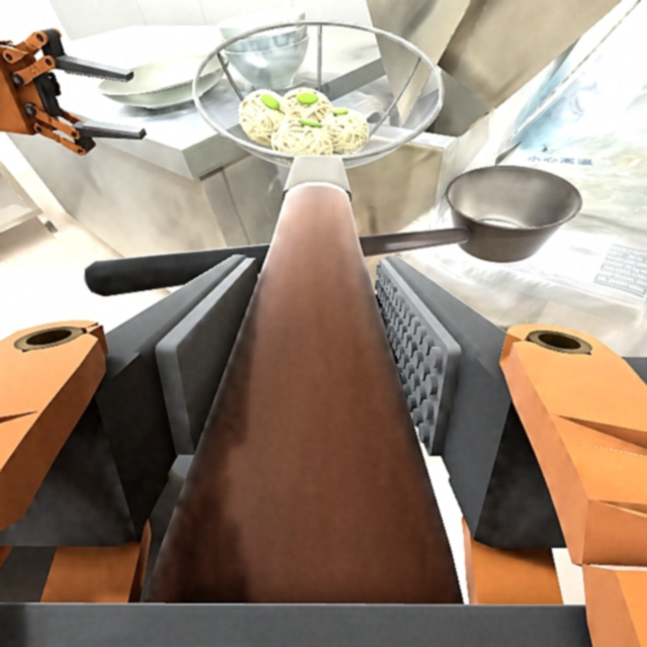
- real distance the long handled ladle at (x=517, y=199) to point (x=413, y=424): 0.54 meters
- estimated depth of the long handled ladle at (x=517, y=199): 0.48 meters
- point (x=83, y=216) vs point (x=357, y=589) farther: Point (x=83, y=216)
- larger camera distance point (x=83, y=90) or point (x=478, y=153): Point (x=83, y=90)
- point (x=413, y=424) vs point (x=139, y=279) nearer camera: Point (x=413, y=424)
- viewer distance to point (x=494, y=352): 0.04 meters
